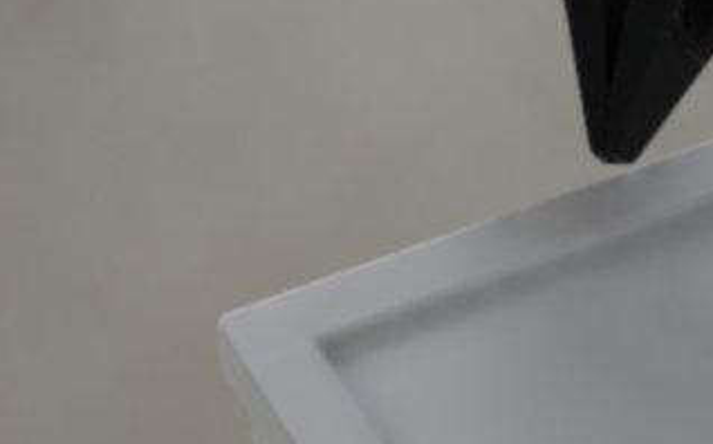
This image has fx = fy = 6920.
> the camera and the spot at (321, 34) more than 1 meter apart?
yes
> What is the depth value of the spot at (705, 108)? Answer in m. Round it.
2.2 meters
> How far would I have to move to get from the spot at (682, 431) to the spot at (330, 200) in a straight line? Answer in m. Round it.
0.4 meters
